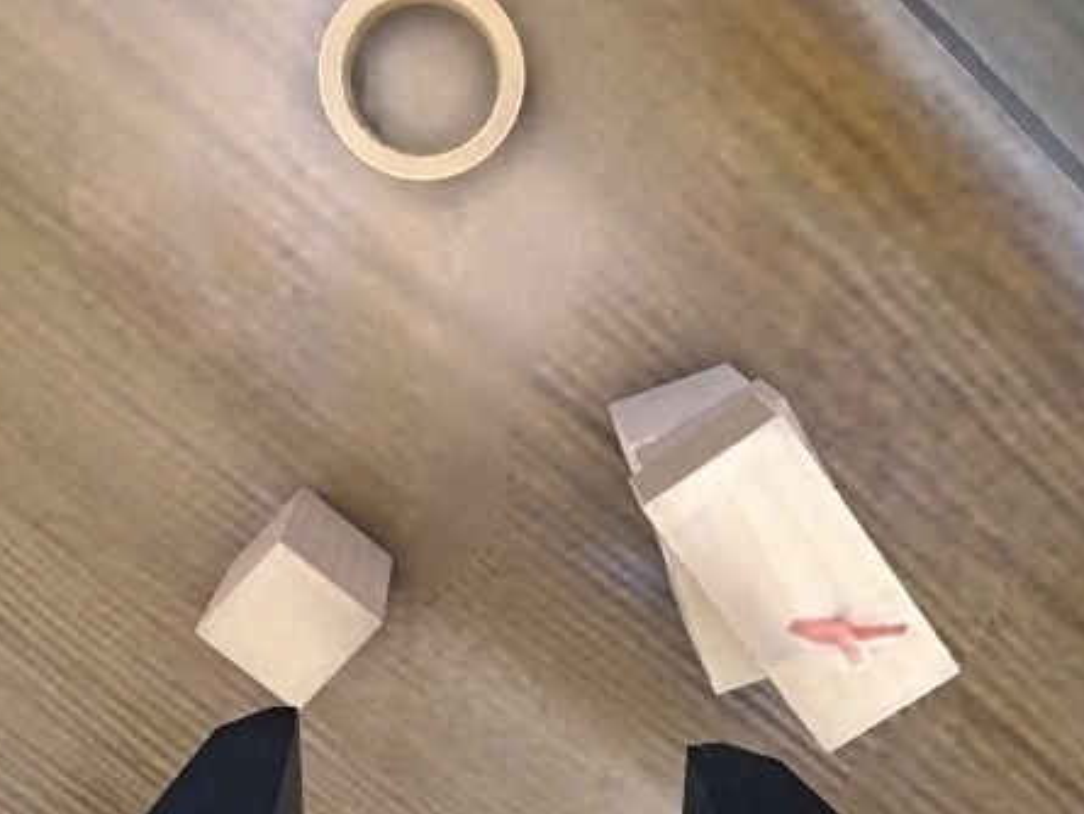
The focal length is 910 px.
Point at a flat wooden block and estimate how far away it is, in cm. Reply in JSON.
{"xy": [768, 581], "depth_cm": 16.0}
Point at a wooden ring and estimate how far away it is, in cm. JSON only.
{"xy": [339, 110], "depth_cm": 18.4}
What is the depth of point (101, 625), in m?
0.226
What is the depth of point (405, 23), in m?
0.195
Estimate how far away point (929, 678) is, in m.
0.164
